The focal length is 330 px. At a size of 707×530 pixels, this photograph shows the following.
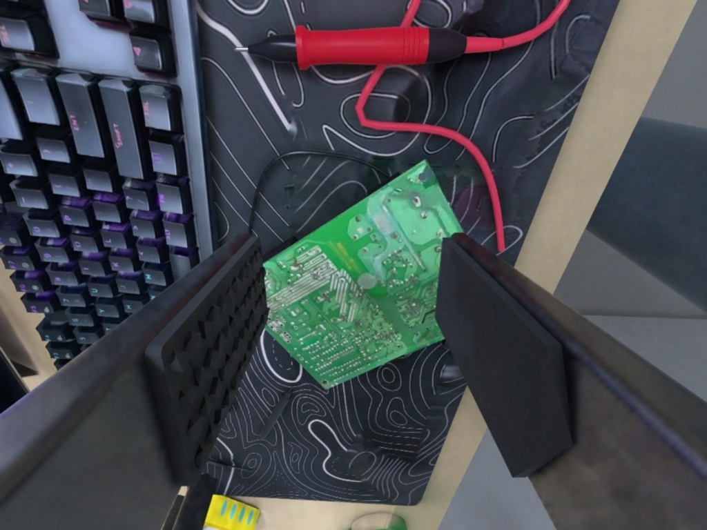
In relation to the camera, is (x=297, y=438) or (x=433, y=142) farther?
(x=297, y=438)

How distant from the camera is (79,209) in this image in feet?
0.644

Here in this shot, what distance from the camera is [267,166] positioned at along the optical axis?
209 millimetres

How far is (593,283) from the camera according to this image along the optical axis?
1.195 metres

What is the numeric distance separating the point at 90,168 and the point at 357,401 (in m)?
0.297

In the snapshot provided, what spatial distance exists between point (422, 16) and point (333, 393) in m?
0.314

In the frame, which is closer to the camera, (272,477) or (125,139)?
(125,139)

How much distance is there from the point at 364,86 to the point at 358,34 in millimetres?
28

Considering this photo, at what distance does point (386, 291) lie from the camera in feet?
0.685

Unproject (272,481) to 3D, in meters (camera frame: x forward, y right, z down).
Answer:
(0.430, -0.106, 0.283)

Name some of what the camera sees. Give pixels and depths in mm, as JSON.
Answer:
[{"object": "black cord", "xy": [275, 161], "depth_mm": 207}, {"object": "red probe", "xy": [419, 47], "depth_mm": 168}]

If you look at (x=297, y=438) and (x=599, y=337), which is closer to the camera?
(x=599, y=337)

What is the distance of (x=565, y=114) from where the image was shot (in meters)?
0.201

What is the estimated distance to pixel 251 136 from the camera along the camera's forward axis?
8.05 inches

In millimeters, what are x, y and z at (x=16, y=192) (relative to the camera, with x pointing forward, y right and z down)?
(188, -193, -41)

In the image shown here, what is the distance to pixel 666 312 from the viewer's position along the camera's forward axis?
127.8 cm

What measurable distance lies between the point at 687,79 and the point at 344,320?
3.924 feet

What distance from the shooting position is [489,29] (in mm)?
178
